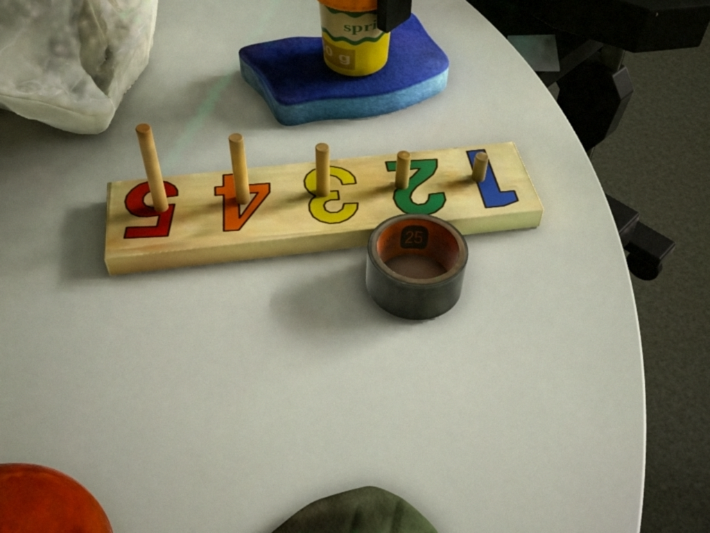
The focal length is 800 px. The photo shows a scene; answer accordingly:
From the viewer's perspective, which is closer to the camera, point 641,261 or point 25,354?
point 25,354

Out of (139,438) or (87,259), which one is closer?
(139,438)

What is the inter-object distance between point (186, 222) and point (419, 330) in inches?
4.97

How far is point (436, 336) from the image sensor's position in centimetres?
37.0

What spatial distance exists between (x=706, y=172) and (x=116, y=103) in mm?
1865

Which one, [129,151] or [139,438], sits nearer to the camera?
[139,438]

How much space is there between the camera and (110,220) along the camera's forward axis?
395 millimetres

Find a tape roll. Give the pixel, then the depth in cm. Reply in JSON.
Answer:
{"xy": [414, 240], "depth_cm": 39.4}

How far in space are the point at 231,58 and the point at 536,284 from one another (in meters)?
0.245

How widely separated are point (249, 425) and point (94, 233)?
13.9 centimetres

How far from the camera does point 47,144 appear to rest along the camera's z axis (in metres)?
0.451

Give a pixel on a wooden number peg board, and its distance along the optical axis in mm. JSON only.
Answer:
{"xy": [337, 192], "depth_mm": 411}

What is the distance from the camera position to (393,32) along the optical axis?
49.5 centimetres

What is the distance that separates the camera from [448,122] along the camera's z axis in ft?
1.540

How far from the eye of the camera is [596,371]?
0.359 m

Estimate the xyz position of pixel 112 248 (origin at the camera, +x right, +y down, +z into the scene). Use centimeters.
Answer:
(-11.6, -0.9, 38.3)

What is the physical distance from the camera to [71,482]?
0.863 ft

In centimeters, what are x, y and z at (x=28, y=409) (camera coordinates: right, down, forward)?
(-13.9, 6.1, 34.1)

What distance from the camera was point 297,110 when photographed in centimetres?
45.6
